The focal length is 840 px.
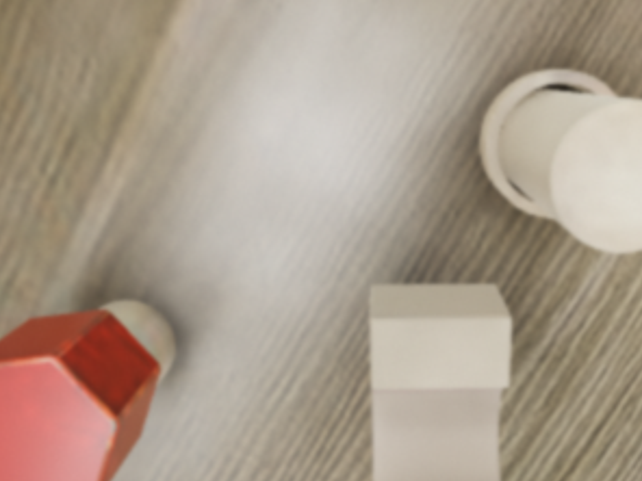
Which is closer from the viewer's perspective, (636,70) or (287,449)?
(636,70)

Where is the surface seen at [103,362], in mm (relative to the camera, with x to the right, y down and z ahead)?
(-53, 30, 209)

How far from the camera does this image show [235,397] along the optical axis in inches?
10.53

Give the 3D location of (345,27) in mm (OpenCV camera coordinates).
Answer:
(7, -60, 243)

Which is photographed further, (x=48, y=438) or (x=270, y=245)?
(x=270, y=245)

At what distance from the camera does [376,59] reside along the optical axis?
244mm

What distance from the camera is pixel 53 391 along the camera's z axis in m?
0.195

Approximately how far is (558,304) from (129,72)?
0.145 meters

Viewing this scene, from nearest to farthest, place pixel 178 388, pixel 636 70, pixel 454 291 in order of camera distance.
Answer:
pixel 454 291 → pixel 636 70 → pixel 178 388

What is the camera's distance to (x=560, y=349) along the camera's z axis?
0.842ft

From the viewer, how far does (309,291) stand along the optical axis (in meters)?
0.259

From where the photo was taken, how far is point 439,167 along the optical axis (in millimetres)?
249

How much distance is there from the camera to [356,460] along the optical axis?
10.58 inches

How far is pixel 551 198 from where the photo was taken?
160mm

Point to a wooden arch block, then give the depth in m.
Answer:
(424, 365), 0.171 m

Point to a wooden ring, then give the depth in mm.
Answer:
(530,85), 227 mm

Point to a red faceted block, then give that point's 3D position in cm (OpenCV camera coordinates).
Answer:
(90, 371), at (-5.4, 3.1, 20.2)

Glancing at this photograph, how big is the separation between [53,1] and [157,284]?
0.280 ft

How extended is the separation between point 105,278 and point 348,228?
0.076 m

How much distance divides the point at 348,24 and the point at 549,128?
3.51 inches
